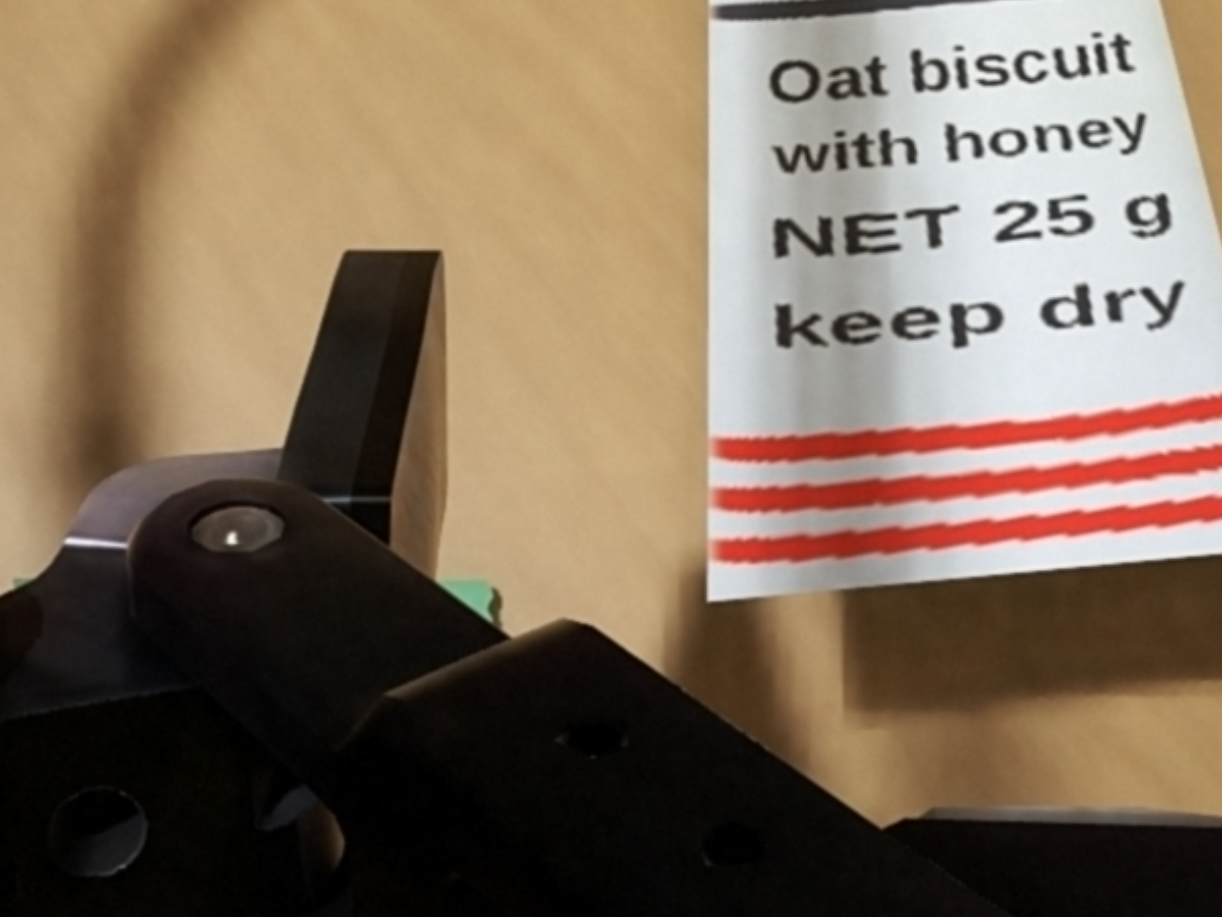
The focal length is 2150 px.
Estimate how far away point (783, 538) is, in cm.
18.7
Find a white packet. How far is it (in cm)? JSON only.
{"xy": [954, 111], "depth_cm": 21.7}
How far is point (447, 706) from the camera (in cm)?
9.3
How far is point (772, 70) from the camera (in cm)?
22.3
